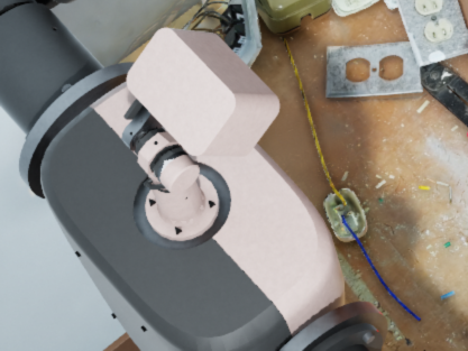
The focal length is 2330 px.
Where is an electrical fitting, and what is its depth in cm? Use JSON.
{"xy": [351, 208], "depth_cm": 272.3}
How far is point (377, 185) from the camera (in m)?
2.73
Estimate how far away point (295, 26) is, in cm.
283.5
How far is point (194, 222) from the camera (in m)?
2.14
